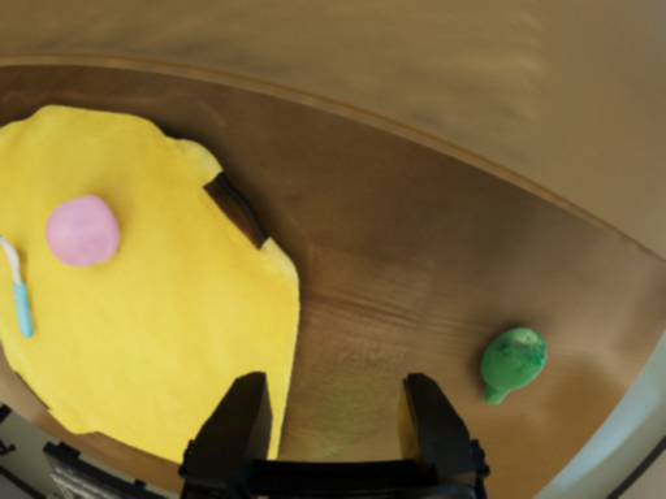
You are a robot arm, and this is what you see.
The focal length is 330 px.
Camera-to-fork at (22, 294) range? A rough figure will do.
approx. 18 centimeters
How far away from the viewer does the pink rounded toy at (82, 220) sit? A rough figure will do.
approx. 14 centimeters
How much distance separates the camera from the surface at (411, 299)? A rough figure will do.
approx. 19 centimeters
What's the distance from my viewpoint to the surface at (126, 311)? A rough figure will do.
approx. 19 centimeters
